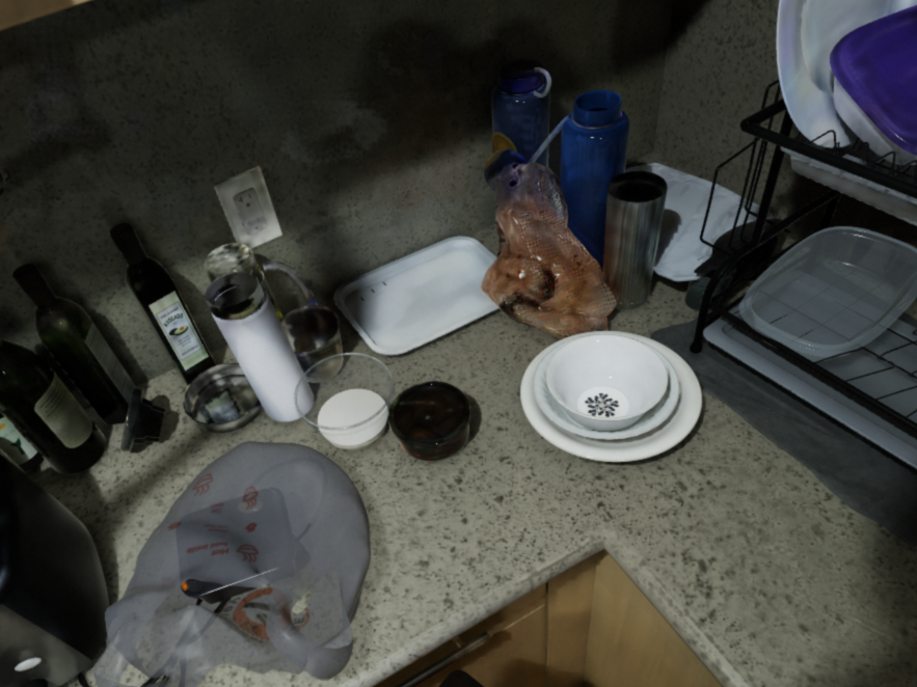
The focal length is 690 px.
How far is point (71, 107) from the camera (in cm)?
80.8
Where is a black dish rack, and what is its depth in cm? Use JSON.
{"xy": [892, 399], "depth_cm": 82.4}
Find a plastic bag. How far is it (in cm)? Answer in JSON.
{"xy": [324, 534], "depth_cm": 77.5}
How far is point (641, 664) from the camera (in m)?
0.954
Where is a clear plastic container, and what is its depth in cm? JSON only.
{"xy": [857, 259], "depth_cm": 93.3}
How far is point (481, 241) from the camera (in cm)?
120.3
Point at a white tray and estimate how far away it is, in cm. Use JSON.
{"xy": [428, 303], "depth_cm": 111.4}
